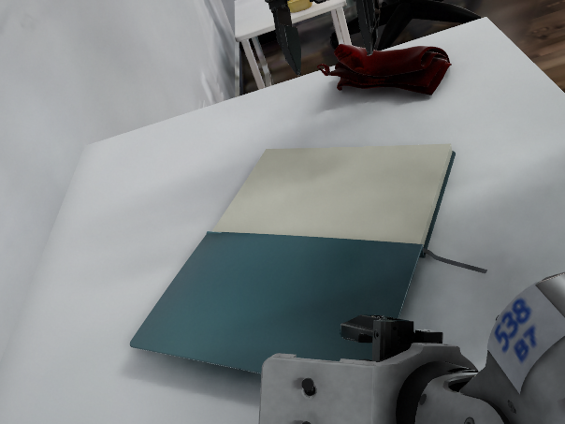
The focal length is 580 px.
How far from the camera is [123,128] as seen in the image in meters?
1.034

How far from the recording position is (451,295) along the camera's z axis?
45.1cm

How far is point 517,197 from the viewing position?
20.09 inches

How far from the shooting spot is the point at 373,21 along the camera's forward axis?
57.3 cm

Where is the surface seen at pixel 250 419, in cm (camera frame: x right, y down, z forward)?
(-2.3, 15.0, 41.8)

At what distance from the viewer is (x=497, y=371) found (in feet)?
0.720

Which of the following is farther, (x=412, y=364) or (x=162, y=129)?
(x=162, y=129)

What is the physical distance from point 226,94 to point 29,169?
1561 millimetres

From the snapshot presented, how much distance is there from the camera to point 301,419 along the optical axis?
281mm

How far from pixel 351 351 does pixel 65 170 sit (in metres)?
0.524

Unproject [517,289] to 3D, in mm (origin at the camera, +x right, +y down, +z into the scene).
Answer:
(175, 58, 437)

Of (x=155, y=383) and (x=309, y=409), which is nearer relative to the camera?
(x=309, y=409)

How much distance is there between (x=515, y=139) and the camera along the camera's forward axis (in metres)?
0.570

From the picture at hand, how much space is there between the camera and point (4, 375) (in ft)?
1.736

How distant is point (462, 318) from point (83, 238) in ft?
1.431

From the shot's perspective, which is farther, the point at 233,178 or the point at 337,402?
the point at 233,178

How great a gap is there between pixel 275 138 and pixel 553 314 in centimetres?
53.6
